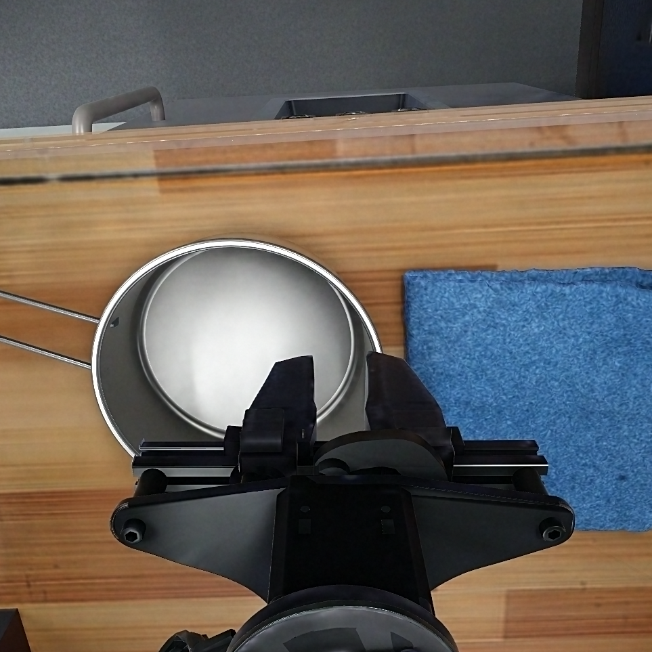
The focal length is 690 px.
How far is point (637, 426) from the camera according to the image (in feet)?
0.889

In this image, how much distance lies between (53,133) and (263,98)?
7.88 inches

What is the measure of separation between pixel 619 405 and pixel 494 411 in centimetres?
4.7

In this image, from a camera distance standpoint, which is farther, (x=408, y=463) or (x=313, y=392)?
(x=313, y=392)

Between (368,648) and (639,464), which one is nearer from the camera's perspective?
(368,648)

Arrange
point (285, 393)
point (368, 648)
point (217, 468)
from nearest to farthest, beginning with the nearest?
point (368, 648), point (217, 468), point (285, 393)

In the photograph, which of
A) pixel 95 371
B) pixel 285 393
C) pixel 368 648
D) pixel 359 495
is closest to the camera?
pixel 368 648

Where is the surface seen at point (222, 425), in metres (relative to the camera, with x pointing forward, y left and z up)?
(0.278, 0.042, -0.040)

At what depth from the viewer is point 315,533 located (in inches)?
5.29

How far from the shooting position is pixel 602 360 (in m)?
0.260

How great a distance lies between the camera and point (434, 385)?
26.6cm

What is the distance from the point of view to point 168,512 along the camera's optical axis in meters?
0.152

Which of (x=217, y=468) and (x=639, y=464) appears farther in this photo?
(x=639, y=464)

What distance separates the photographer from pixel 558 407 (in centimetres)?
27.0

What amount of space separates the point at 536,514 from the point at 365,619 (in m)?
0.063

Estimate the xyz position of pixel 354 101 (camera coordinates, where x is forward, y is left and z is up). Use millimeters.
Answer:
(510, -21, 164)

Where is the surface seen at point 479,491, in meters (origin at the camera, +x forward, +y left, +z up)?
(0.151, -0.033, -0.036)

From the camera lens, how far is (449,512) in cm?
15.2

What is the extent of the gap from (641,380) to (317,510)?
0.172 m

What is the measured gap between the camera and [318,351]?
0.870 ft

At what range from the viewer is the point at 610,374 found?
262mm

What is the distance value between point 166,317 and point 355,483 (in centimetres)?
13.5
